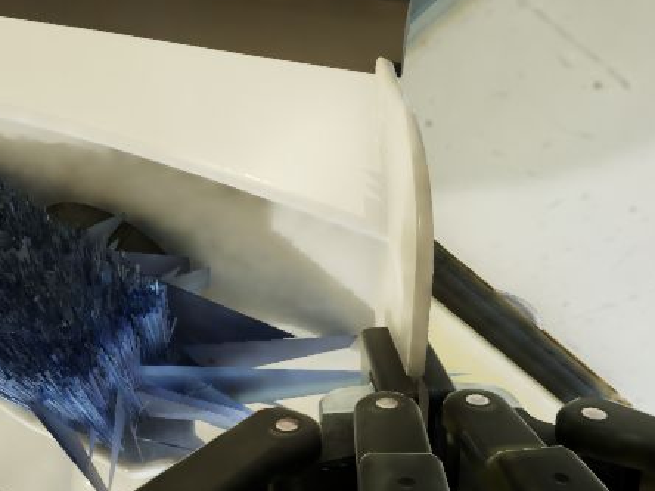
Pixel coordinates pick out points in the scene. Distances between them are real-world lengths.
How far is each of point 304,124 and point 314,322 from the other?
8.3cm

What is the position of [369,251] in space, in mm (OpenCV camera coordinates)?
(10, 2, 168)

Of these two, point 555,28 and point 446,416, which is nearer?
point 446,416

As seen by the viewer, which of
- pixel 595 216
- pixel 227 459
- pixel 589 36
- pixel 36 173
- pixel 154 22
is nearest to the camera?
pixel 227 459

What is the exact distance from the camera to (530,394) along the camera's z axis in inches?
16.21

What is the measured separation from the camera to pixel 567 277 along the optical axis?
0.371 meters

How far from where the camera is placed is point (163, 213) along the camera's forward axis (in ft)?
0.610

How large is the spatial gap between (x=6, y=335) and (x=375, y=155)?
0.099 meters

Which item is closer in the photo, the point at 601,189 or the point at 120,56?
the point at 120,56

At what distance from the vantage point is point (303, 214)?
6.52 inches

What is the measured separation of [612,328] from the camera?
0.391 metres

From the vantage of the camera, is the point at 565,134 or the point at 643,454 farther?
the point at 565,134

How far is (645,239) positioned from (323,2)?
26.9 cm

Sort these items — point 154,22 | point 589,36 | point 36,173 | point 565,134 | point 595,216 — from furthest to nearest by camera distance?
point 595,216, point 565,134, point 589,36, point 36,173, point 154,22

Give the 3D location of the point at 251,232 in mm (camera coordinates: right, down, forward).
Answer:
(-20, -3, 178)

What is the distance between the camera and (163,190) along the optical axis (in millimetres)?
178

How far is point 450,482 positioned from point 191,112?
0.087 m

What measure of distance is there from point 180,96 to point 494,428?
86 millimetres

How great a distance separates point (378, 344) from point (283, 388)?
4.3 cm

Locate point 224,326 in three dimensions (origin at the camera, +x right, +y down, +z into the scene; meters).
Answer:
(-0.029, 0.023, 0.190)

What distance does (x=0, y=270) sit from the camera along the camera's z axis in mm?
170

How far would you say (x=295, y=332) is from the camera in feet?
0.689

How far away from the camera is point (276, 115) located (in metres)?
0.133
